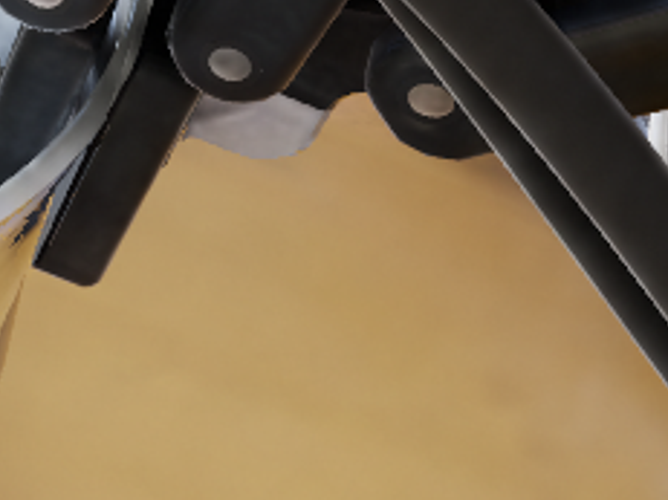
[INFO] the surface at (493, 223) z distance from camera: 20.0 inches
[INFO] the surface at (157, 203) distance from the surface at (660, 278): 13.5 inches
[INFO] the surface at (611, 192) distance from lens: 6.2 inches
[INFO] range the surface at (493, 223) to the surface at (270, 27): 8.3 inches
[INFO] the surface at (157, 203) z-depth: 19.7 inches
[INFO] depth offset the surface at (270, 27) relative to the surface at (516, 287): -7.9 inches
